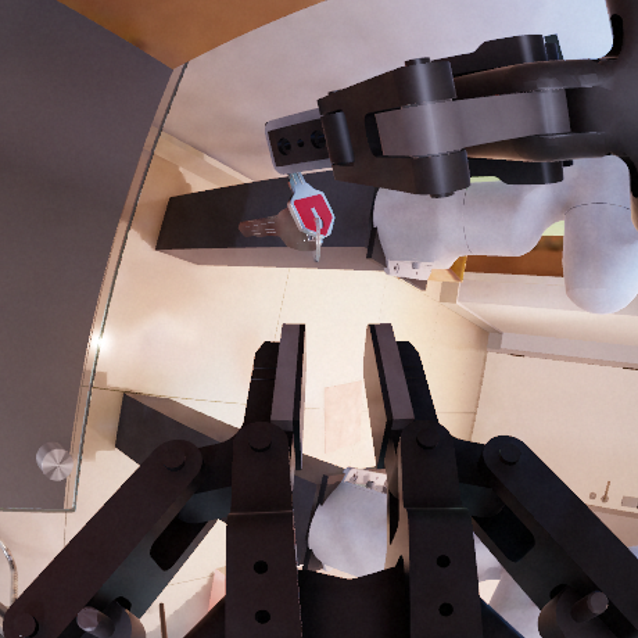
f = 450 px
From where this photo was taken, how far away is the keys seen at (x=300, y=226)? 7 in
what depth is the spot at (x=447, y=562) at 3 in
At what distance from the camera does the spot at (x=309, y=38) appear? 21 in
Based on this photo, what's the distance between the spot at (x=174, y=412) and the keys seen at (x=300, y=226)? 34 in
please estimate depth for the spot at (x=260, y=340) 53 in
